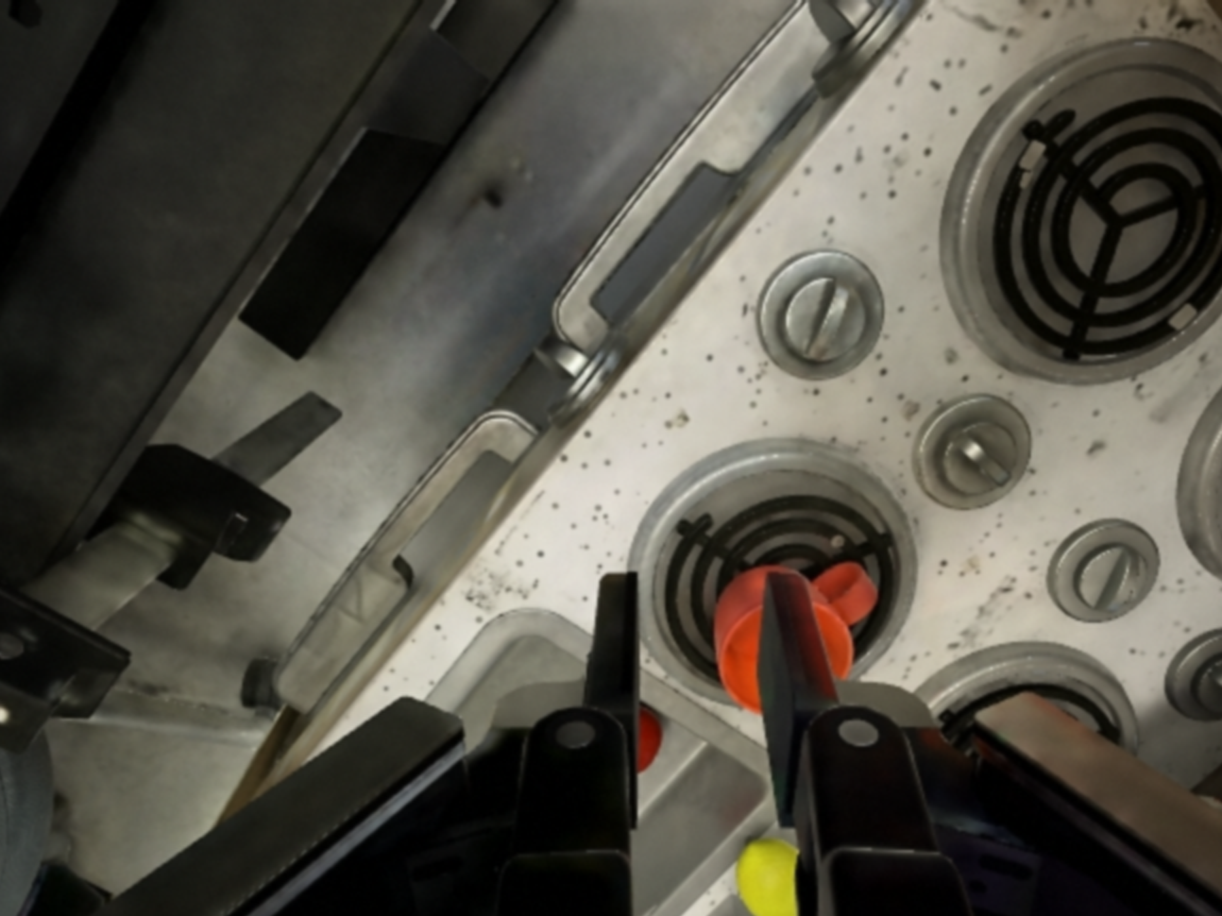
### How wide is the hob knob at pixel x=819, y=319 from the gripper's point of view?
3.4 centimetres.

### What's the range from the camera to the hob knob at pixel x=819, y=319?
33.9 centimetres.

